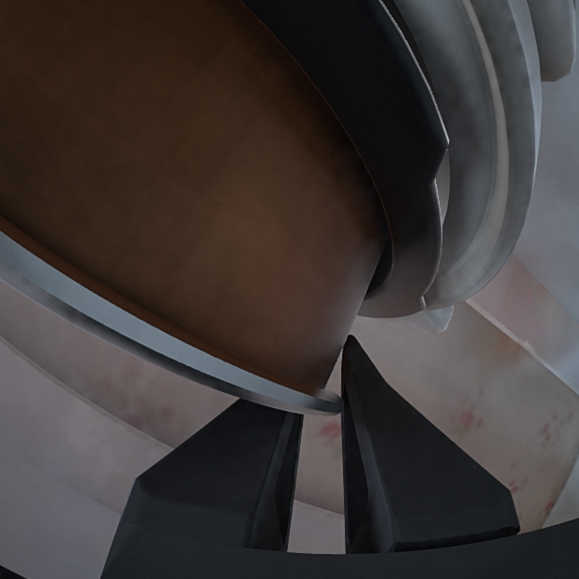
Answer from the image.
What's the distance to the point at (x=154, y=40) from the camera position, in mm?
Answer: 33
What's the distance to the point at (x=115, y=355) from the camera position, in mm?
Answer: 330
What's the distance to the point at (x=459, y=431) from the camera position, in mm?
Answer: 434
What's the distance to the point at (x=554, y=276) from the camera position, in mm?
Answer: 401
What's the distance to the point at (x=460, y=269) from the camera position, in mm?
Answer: 98
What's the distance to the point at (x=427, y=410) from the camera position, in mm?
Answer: 421
